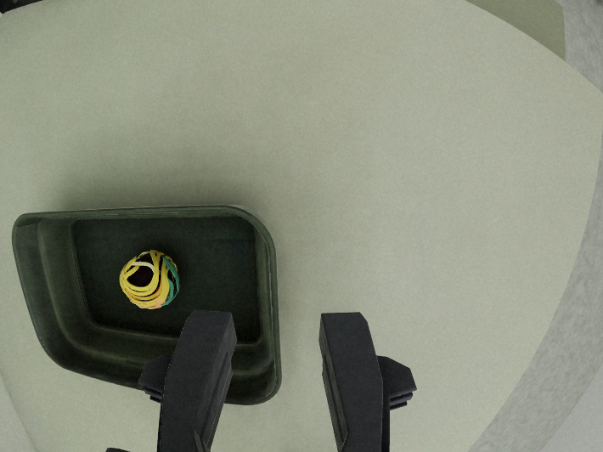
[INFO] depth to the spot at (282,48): 14.7 centimeters
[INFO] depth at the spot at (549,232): 16.6 centimeters
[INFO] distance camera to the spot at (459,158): 15.8 centimeters
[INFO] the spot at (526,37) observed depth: 13.8 centimeters
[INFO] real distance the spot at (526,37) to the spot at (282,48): 17.5 centimeters
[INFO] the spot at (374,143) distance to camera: 15.8 centimeters
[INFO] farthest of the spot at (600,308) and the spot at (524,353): The spot at (600,308)
